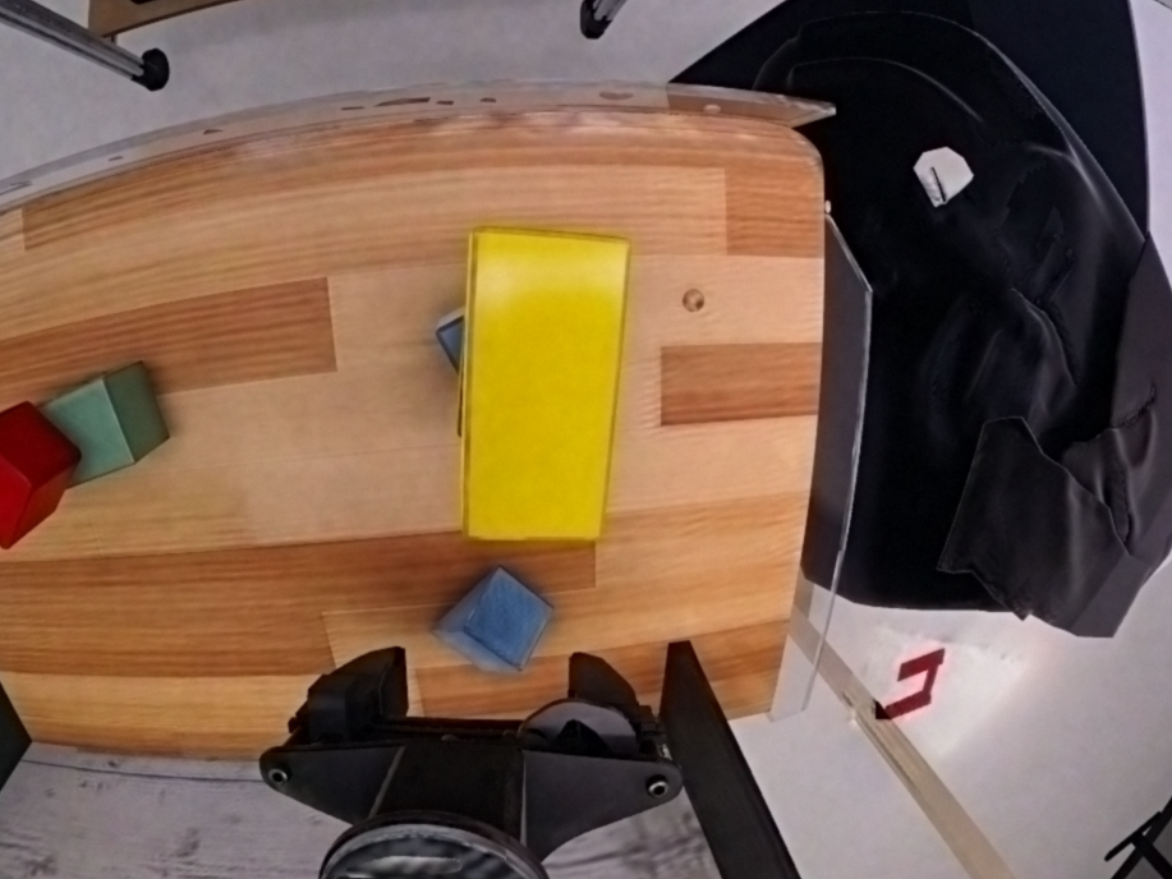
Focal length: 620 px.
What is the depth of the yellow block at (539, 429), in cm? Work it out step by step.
True size: about 5.9 cm
Edge pixels: (533, 540), (550, 230)
Size in the image = sqrt((550 - 533)^2 + (540 - 230)^2) = 310 px
Depth = focal length * true size / size in the image = 620 * 5.9 / 310 = 11.8 cm
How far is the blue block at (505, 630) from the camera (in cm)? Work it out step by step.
True size: about 3.2 cm
Edge pixels: (464, 597), (532, 652)
Size in the image = sqrt((532 - 464)^2 + (652 - 597)^2) = 87 px
Depth = focal length * true size / size in the image = 620 * 3.2 / 87 = 22.8 cm
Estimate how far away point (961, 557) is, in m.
0.27
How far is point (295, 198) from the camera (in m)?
0.17
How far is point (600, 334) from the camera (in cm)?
11.1
